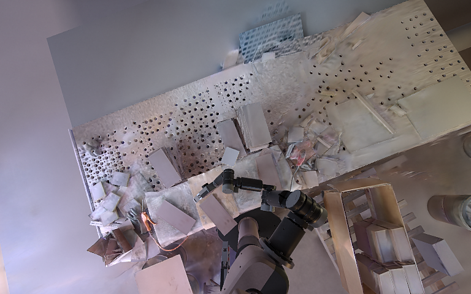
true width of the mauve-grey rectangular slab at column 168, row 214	0.13 m
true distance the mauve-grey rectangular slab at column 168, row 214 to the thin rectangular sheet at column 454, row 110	2.24 m
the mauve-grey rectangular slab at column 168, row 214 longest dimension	0.27 m
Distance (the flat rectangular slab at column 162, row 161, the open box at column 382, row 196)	1.86 m
